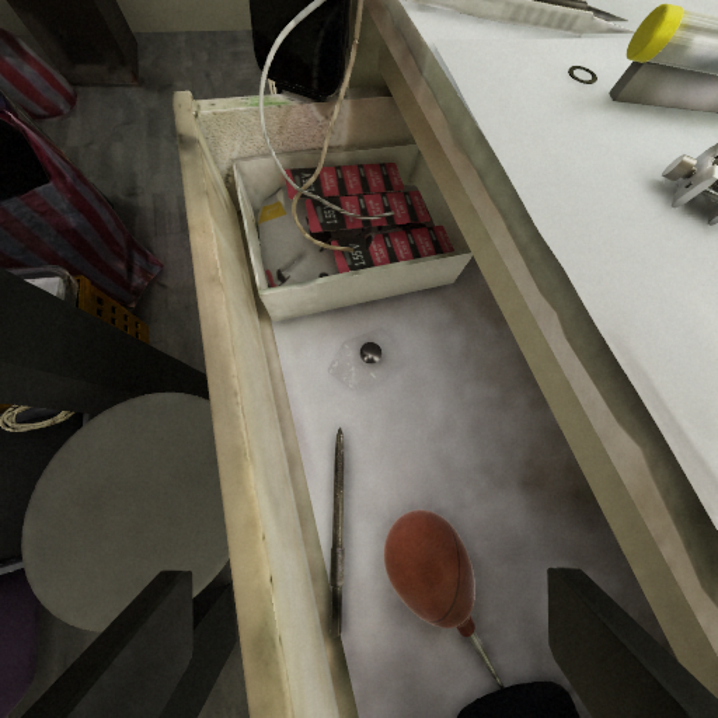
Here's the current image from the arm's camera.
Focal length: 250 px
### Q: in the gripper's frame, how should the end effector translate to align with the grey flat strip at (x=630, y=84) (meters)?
0.134 metres right, 0.201 metres up.

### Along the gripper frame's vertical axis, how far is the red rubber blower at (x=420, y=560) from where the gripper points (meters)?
0.069 metres down.

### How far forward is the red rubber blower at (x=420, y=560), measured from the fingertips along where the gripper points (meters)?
Around 0.091 metres.

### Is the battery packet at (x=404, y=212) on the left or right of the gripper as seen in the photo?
Right.

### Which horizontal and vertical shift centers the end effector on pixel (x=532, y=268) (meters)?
0.073 metres right, 0.102 metres up.

